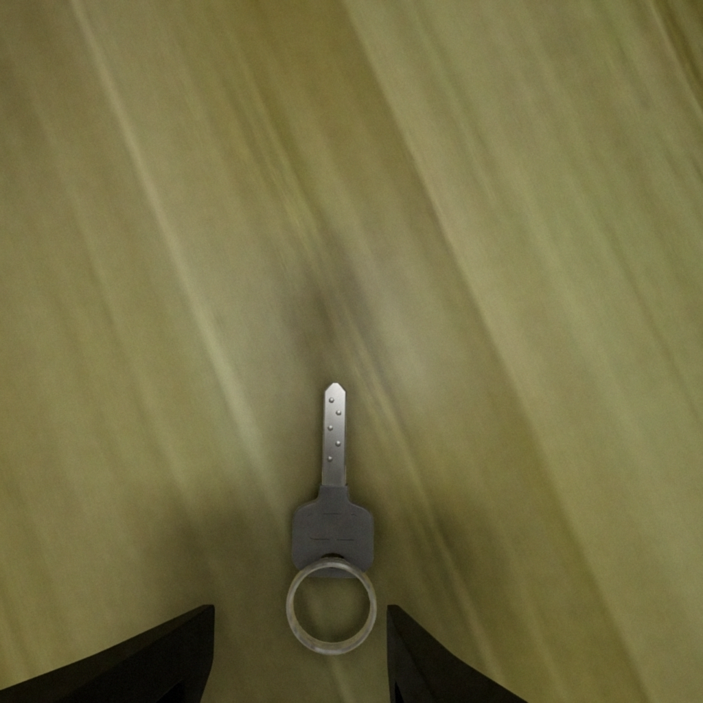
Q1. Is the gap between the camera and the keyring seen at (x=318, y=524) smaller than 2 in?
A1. No.

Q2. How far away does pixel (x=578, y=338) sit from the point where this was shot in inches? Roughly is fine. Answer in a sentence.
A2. It's about 4 in away.

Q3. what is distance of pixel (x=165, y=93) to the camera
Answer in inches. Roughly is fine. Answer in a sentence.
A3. It's 5 in away.

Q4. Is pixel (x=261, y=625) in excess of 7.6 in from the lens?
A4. No.

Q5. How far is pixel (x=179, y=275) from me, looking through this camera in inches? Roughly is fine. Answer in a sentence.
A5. I'd estimate 5 in.

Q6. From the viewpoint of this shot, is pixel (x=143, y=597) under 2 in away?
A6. No.

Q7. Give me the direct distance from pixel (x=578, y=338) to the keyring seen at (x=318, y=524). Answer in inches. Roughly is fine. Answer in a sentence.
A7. I'd say 4 in.

